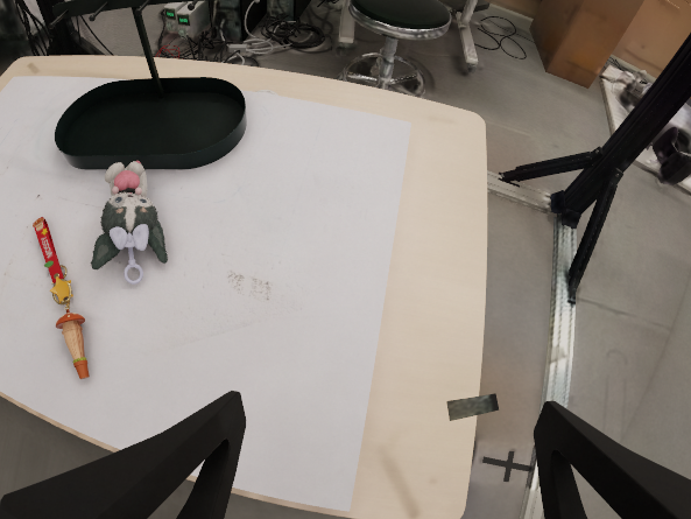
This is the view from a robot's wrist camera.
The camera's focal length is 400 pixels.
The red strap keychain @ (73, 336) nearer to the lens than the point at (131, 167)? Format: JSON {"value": true}
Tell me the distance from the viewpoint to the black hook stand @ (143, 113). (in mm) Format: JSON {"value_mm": 518}
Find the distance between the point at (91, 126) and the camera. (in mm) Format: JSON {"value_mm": 502}
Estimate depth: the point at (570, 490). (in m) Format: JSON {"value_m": 0.083}
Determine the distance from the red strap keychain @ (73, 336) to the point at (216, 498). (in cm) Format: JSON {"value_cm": 35.9}
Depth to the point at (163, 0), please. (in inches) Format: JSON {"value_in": 14.5}
